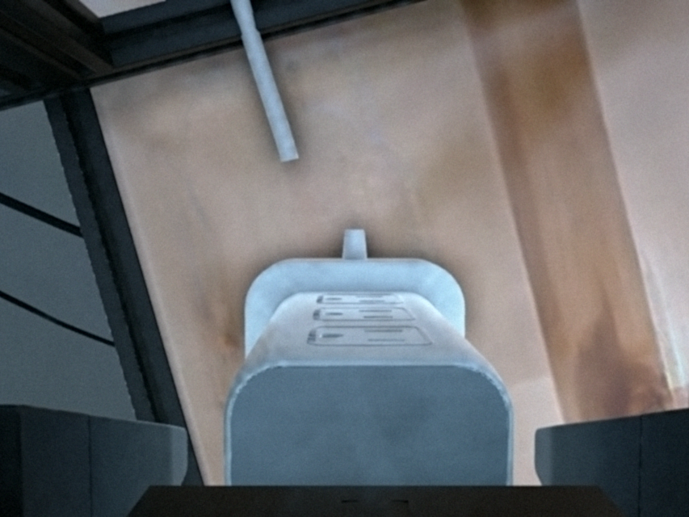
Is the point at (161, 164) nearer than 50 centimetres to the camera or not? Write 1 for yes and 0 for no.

1

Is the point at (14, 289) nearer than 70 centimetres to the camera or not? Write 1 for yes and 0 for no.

0

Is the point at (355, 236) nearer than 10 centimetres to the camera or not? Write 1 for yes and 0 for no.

0

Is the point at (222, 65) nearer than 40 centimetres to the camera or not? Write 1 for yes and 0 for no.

1

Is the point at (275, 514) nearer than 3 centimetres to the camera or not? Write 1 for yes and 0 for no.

0

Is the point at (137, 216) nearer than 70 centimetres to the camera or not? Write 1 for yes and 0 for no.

1

